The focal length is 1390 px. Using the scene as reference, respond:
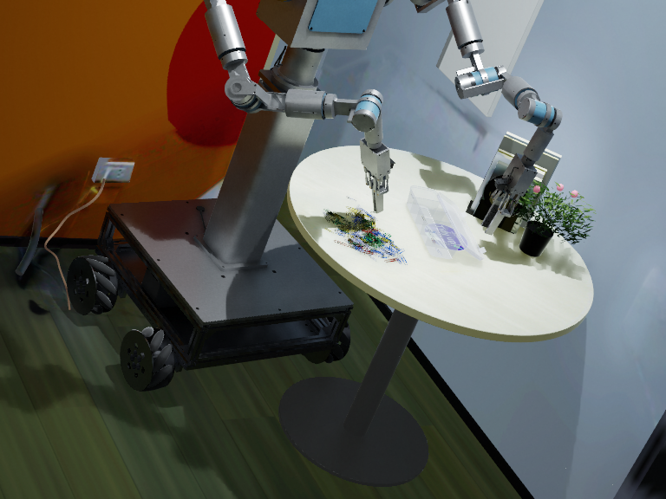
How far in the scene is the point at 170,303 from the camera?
4.143 m

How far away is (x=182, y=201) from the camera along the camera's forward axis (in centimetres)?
435.8

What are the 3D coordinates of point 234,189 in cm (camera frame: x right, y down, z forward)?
(-28.6, -17.5, 404.5)

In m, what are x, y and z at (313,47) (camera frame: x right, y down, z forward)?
(-0.053, -0.545, 3.749)

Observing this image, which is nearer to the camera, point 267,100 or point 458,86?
point 267,100

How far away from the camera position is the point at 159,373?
3.931m

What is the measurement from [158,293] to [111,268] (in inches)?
7.51

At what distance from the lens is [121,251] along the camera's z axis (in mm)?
4309

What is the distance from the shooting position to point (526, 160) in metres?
3.698

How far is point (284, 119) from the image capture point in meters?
3.883

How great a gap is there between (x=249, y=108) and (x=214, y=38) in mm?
200

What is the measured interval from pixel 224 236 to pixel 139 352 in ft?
1.407

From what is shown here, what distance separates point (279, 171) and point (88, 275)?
26.06 inches

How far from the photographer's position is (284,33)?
146.21 inches

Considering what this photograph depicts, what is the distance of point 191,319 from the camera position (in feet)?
12.778

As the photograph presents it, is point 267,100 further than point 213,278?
No

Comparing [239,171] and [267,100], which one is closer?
[267,100]
